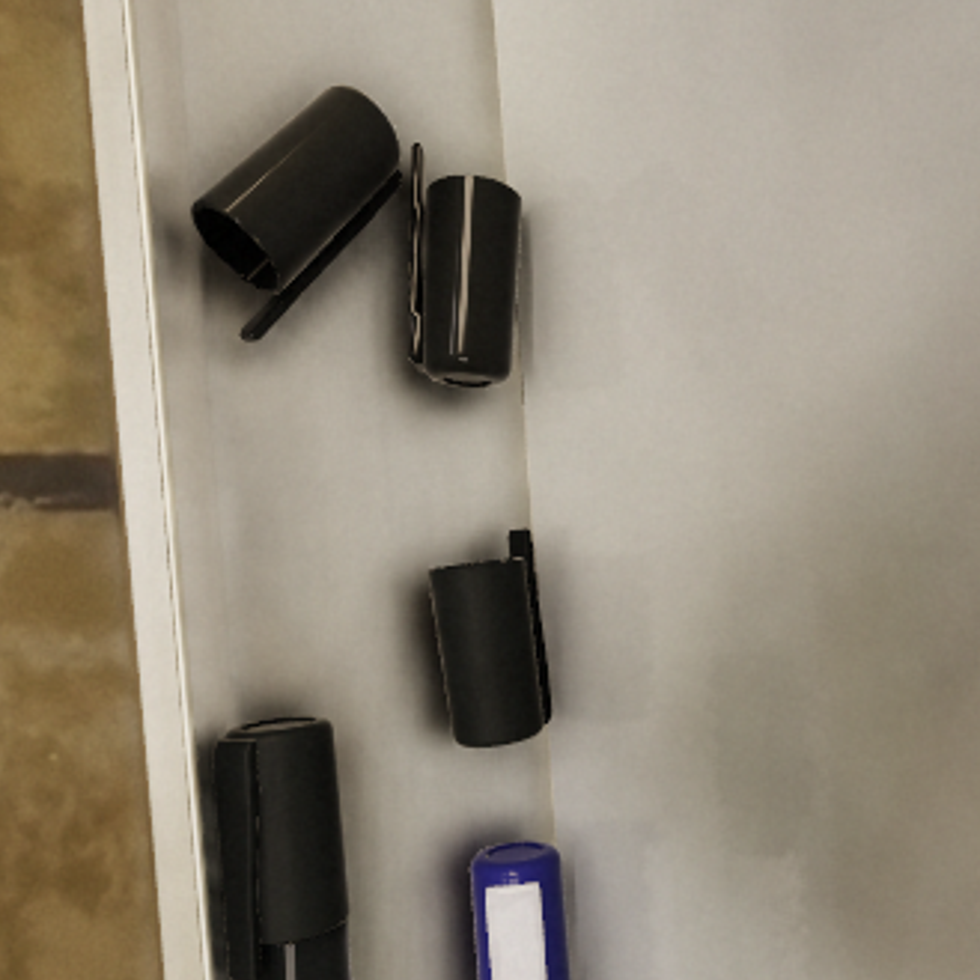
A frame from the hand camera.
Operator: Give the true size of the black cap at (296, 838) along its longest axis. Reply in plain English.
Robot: At its longest, the black cap at (296, 838) measures roughly 33 millimeters.
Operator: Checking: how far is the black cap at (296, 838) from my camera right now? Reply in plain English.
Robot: In camera coordinates, the black cap at (296, 838) has a depth of 130 millimeters.
